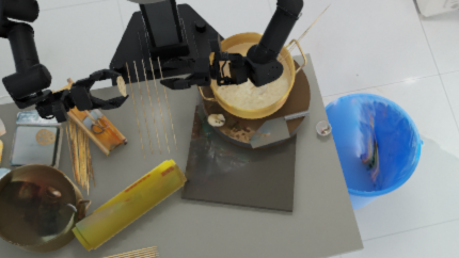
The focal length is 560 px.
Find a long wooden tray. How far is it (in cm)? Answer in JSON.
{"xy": [114, 139], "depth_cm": 203.6}
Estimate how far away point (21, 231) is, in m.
1.901
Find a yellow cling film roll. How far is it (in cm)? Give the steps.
Location: (93, 238)
Opposite edges: (79, 240), (179, 168)
Size in pixels = sqrt((179 - 79)**2 + (240 - 168)**2) = 123 px
Physical size ~ 40.8 cm
Distance from the camera = focal length * physical size / size in pixels = 560 * 40.8 / 123 = 185.8 cm
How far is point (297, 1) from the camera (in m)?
1.690
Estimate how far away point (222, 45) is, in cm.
200.7
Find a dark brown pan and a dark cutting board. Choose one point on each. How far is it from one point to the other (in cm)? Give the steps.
Dark brown pan: pixel (41, 219), depth ~ 191.7 cm
Dark cutting board: pixel (233, 164), depth ~ 204.9 cm
Gap across the image ~ 67.0 cm
Depth gap = 204.9 - 191.7 = 13.2 cm
Distance = sqrt(gap across the image**2 + depth gap**2) = sqrt(67.0**2 + 13.2**2) = 68.3 cm
